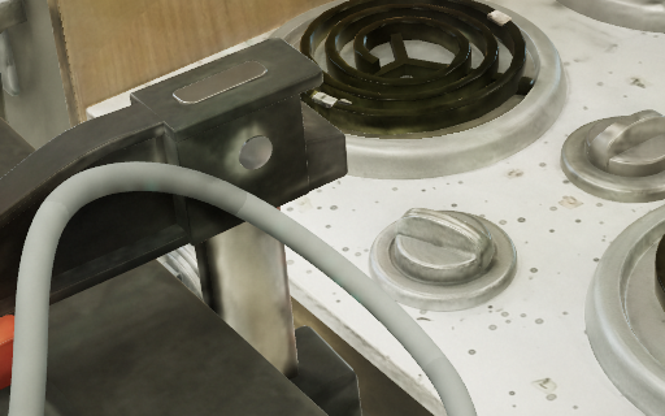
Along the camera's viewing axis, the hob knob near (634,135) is 58 cm out.
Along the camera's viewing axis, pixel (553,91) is 62 cm out.
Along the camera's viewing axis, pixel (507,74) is 61 cm out.
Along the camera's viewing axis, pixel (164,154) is 27 cm out.
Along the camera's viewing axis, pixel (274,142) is 28 cm out.
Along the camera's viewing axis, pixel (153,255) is 27 cm out.
